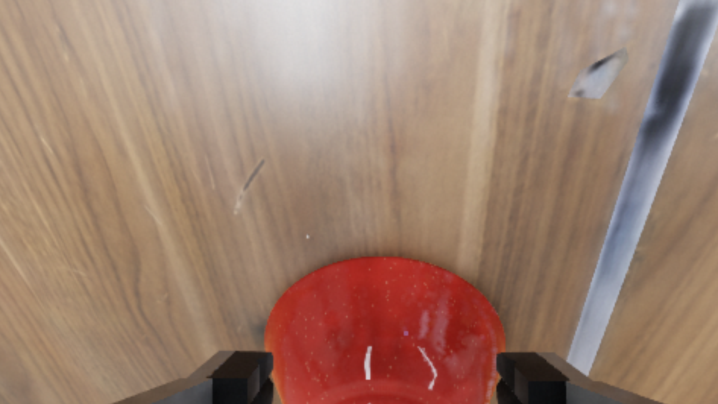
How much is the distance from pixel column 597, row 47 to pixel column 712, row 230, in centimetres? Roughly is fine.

I'd say 12 cm.

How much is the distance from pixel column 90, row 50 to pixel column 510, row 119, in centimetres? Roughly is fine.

I'd say 19 cm.

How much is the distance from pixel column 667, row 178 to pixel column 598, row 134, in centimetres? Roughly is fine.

I'd say 4 cm.

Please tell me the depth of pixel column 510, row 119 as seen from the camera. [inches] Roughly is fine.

Pixel column 510, row 119 sits about 5 in away.

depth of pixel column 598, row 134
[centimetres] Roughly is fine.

The depth is 13 cm.

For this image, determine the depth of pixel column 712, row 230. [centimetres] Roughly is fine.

It's roughly 15 cm from the lens.

